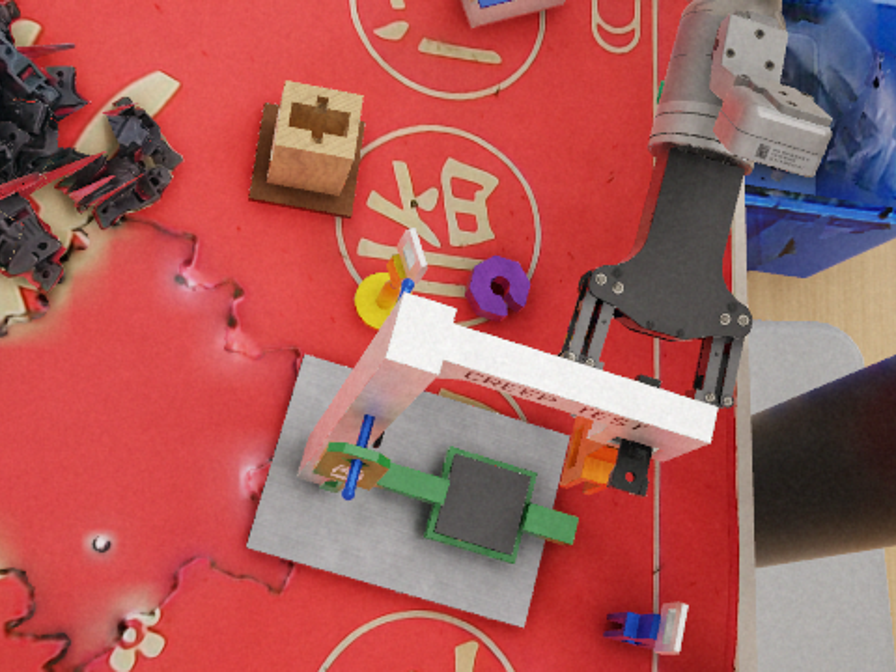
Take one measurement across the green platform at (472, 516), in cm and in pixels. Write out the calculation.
Actual size ≈ 6.0 cm
Endpoints: (463, 548), (490, 459)
Size in the image = √((490 - 463)² + (548 - 459)²) = 93 px
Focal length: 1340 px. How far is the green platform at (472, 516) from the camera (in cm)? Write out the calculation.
Distance = focal length × actual size / size in the image = 1340 × 6.0 / 93 = 86.5 cm
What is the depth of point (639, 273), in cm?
69.5
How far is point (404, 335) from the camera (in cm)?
52.0
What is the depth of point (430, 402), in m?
0.879
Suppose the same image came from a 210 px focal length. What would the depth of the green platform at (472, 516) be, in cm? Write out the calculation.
Distance = focal length × actual size / size in the image = 210 × 6.0 / 93 = 13.5 cm
